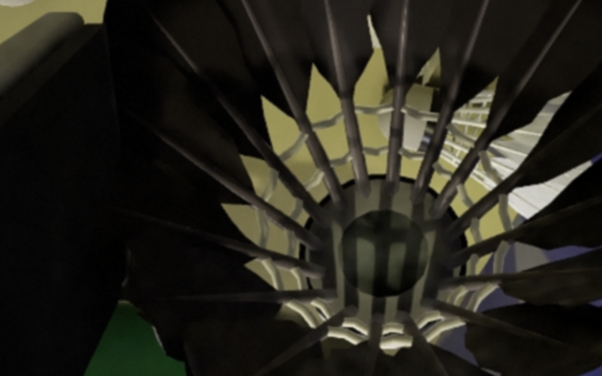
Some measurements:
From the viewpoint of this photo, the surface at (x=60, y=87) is 0.08 m away.
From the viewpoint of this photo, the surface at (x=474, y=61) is 0.12 m away.
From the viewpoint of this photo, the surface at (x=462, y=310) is 0.12 m away.
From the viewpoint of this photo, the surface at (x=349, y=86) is 0.13 m away.
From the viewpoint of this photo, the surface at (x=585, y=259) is 0.10 m away.
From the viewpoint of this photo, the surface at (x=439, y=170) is 0.13 m away.
